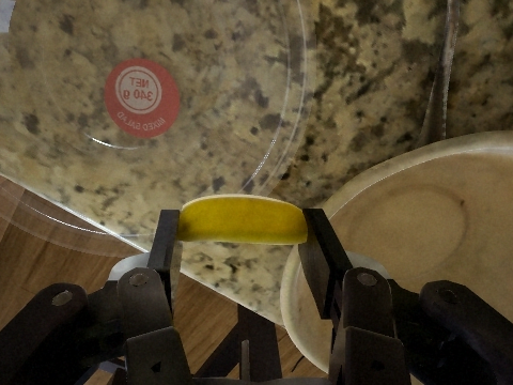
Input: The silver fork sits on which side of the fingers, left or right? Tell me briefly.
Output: My answer: right.
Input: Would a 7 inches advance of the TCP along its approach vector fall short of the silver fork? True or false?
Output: false
